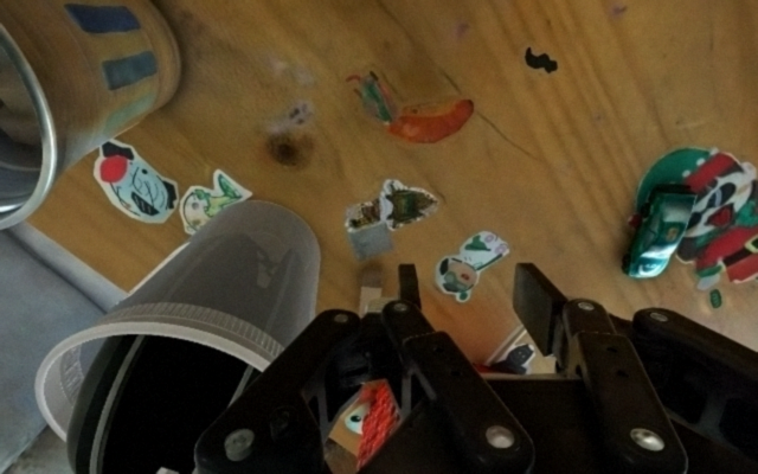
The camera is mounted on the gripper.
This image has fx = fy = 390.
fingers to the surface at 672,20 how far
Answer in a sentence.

Measured at the fingertips, my distance to the surface at 672,20 is 186 millimetres.

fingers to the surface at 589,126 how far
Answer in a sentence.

Measured at the fingertips, my distance to the surface at 589,126 is 145 millimetres.

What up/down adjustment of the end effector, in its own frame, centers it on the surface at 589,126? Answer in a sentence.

For the arm to point straight at the surface at 589,126, its up/down shift in the gripper's own frame is 61 millimetres up.

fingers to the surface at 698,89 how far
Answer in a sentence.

Measured at the fingertips, my distance to the surface at 698,89 is 192 millimetres.

